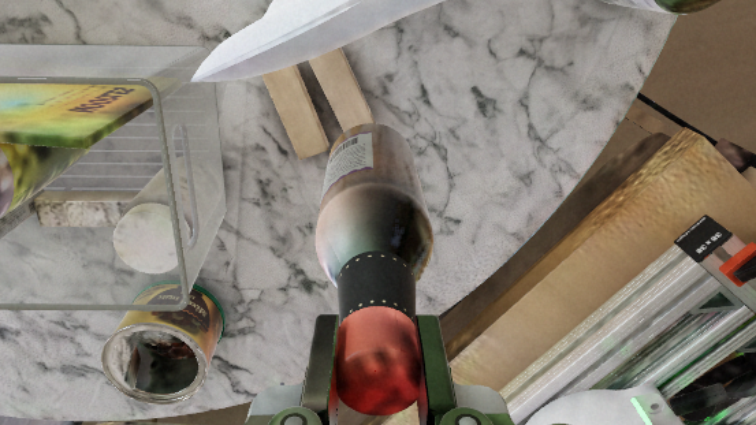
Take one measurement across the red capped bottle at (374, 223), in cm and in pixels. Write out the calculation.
Real span ~ 4.5 cm
Edges: (317, 223), (430, 223)
Apparent span = 430 - 317 = 113 px
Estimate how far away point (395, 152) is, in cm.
25.0
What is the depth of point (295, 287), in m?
0.474
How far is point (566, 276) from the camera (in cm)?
50.8
